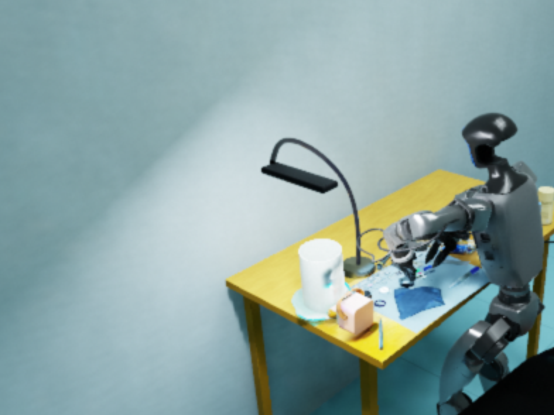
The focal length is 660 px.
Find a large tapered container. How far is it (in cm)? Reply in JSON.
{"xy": [318, 259], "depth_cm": 187.5}
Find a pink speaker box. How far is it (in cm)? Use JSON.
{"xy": [349, 312], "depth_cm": 170.8}
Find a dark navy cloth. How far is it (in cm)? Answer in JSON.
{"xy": [403, 299], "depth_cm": 187.5}
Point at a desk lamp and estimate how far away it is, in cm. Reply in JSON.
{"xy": [297, 174], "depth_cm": 144.4}
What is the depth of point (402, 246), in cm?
176.7
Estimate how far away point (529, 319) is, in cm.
188.1
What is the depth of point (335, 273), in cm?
177.7
